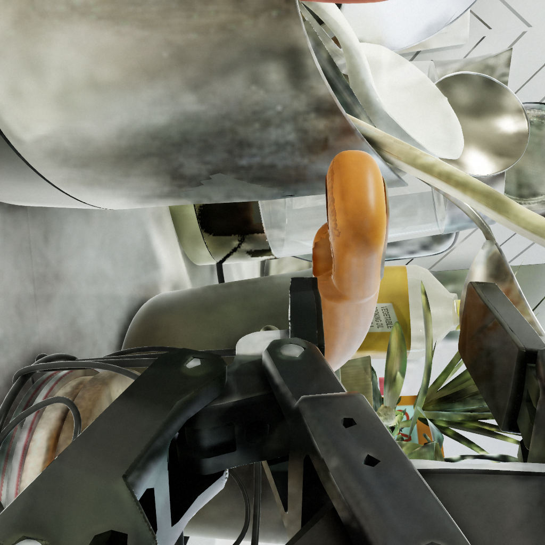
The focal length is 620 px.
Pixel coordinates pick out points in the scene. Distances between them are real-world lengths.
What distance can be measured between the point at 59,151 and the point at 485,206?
5.00 inches

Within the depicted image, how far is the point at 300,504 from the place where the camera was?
0.10 meters

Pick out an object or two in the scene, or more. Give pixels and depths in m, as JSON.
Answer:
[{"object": "wire basket", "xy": [136, 361], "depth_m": 0.239}, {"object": "wooden spatula", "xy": [445, 178], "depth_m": 0.180}, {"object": "potted plant", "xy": [451, 411], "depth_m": 0.656}]

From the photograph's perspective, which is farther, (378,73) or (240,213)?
(240,213)

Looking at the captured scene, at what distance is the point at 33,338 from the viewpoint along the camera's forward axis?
268mm

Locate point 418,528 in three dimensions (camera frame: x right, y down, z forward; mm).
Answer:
(17, 30, 74)

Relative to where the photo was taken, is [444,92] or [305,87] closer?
[305,87]

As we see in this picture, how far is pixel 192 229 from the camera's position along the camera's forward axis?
46.6 cm

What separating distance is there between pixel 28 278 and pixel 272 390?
183mm

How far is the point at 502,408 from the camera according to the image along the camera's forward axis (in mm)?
139

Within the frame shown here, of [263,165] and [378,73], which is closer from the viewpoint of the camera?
[263,165]

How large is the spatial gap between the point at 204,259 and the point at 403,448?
24.8cm

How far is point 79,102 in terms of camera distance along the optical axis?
6.64 inches

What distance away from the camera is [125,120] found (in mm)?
171

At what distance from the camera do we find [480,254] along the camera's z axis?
0.792 feet

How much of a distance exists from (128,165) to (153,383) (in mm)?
100

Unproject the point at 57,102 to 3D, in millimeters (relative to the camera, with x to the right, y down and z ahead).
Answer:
(-59, -46, 170)

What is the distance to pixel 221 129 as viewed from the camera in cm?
17.0
